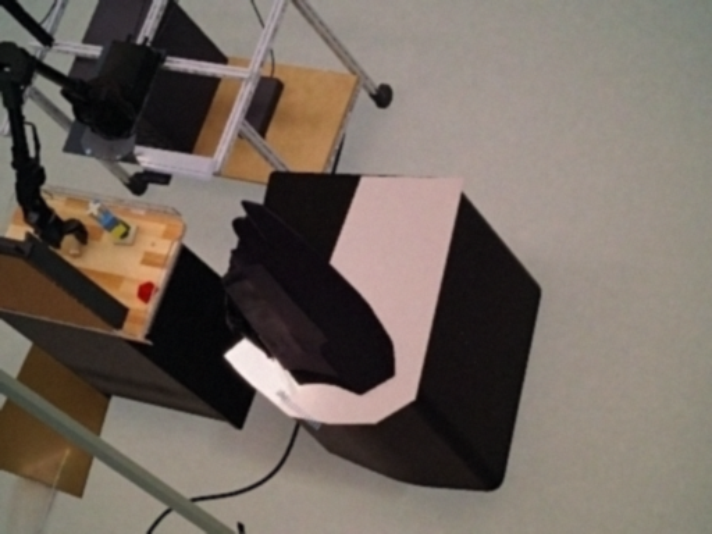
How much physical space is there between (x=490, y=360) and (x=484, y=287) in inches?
5.88

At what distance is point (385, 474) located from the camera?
4.809m

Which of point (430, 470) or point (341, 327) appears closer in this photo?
point (341, 327)

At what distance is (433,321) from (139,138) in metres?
1.003

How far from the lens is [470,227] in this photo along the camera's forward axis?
177.81 inches

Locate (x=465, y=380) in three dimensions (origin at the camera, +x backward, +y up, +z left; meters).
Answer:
(-4.524, -0.215, -0.207)

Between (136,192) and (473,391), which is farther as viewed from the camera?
(136,192)

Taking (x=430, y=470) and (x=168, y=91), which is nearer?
(x=430, y=470)

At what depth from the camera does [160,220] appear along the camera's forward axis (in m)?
4.631

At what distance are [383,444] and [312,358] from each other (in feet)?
0.986

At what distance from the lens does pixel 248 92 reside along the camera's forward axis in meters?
4.685

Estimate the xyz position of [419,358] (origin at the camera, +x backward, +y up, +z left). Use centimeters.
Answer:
(-433.3, -16.5, -11.5)

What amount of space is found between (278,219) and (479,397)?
1.689 feet

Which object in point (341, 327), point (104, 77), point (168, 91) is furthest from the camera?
point (168, 91)

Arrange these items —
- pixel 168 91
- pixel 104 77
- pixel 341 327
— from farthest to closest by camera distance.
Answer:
pixel 168 91 → pixel 104 77 → pixel 341 327

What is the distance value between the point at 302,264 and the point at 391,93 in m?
0.811

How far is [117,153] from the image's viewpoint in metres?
4.705

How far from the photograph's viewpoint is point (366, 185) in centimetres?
453.2

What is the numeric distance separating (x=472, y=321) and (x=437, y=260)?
0.640 feet

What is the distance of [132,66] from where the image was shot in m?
4.708

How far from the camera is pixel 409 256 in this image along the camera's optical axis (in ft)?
14.532

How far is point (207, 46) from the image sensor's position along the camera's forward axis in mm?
5114

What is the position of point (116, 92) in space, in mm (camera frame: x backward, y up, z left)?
(-4653, 340, 468)
